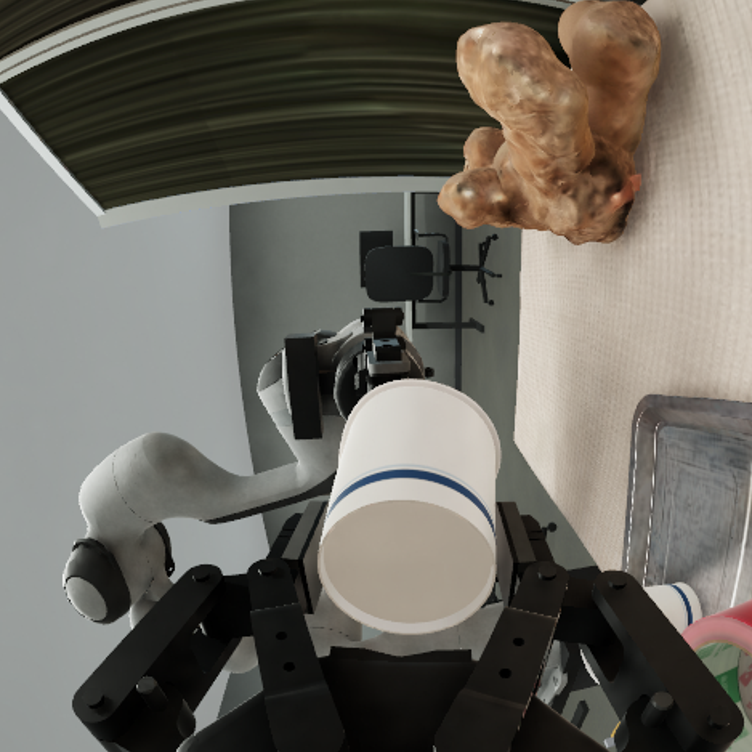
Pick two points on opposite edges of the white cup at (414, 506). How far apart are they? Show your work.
Actual span ~ 5.2 cm
Edges: (328, 503), (495, 510)
Apparent span = sqrt((495 - 328)**2 + (510 - 503)**2) = 167 px
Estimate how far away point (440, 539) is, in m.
0.122
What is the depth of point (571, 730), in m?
0.062
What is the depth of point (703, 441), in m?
0.286
